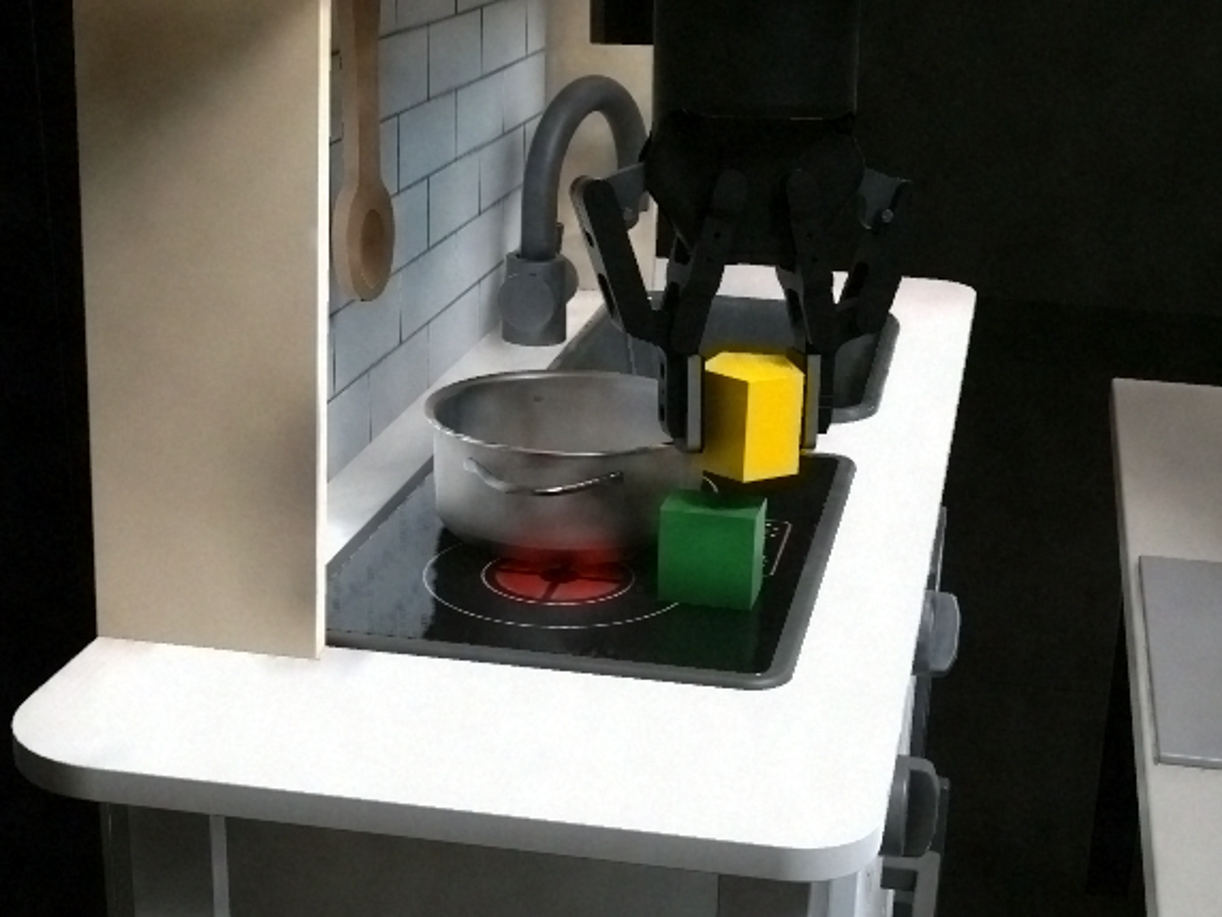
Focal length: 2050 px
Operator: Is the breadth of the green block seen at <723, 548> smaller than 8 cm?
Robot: Yes.
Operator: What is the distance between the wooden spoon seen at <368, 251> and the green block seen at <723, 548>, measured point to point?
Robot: Around 22.4 cm.
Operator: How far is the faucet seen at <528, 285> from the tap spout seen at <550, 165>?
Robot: Around 6.7 cm.
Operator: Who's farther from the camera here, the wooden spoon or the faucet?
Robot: The faucet.
